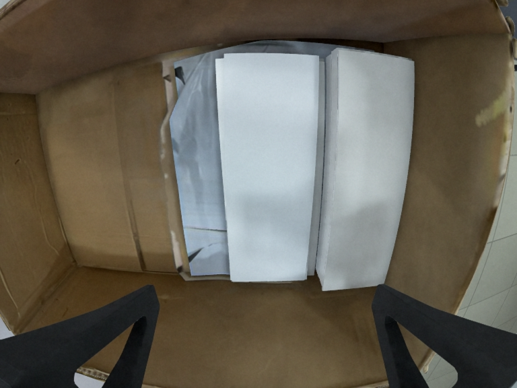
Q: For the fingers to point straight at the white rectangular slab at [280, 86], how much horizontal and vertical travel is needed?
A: right 15 mm / up 97 mm
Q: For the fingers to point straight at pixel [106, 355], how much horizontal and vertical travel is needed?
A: left 190 mm / down 186 mm
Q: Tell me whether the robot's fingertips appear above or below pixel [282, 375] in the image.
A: above
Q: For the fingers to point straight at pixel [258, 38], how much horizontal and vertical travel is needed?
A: left 7 mm / up 155 mm
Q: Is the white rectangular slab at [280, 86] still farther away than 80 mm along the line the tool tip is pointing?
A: yes
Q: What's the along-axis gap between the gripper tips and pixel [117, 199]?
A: 212 mm
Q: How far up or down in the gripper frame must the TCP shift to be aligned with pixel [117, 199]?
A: down 38 mm
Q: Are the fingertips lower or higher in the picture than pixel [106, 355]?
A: higher
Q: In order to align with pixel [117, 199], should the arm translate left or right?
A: left
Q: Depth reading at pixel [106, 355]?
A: 233 mm
